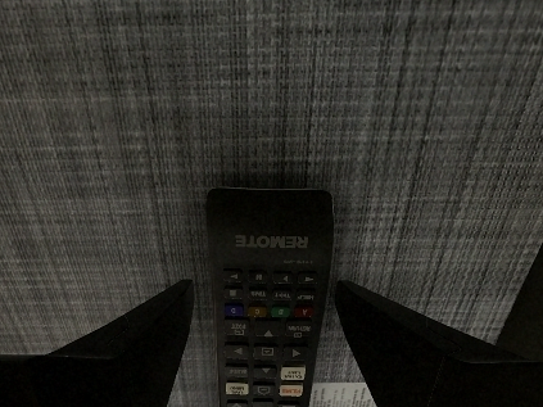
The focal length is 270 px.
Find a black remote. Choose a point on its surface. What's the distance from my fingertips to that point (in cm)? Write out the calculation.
Where the fingertips would meet: at (264, 292), depth ≈ 10.9 cm
Black remote: at (262, 348), depth ≈ 10.7 cm
Ahead = object depth − fingertip depth = 10.7 − 10.9 = -0.2 cm
Right of the fingertips ≈ -0.1 cm
Down from the fingertips ≈ 2.2 cm
Straight-line distance = √(ahead² + right² + down²) = √((-0.2)² + (-0.1)² + 2.2²) = 2.2 cm
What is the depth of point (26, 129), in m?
0.094
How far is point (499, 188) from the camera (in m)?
0.101
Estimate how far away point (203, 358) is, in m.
0.136
